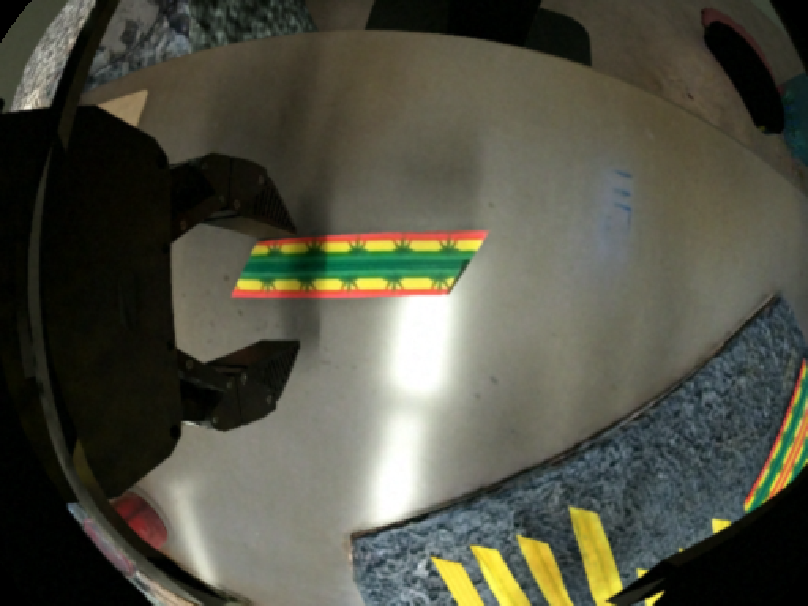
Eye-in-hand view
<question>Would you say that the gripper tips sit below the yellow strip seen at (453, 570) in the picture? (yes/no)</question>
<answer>no</answer>
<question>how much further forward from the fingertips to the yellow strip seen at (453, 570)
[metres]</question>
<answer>0.009 m</answer>
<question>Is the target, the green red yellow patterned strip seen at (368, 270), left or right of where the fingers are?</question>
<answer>right</answer>
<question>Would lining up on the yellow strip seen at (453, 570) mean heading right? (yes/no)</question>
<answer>yes</answer>
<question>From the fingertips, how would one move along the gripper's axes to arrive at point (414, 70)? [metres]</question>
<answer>0.085 m to the right, 0.181 m up, 0.042 m forward</answer>
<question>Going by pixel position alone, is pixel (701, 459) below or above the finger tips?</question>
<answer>below</answer>
